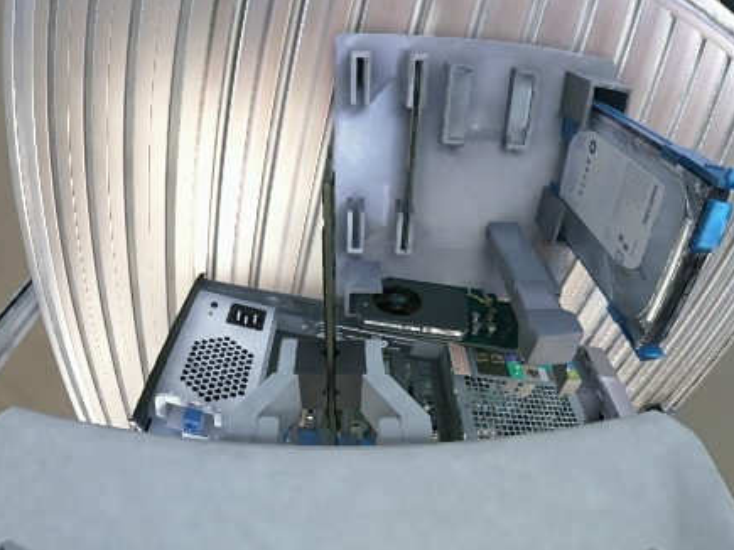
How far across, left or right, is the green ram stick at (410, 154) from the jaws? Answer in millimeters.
49 millimetres to the right

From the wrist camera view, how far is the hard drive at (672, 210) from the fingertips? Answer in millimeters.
around 174 millimetres

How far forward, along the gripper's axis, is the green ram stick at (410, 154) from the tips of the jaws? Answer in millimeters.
around 167 millimetres

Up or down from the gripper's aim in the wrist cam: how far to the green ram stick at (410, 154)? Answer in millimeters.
12 millimetres up

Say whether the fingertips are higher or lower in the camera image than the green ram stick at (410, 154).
lower

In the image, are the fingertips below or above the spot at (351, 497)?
above

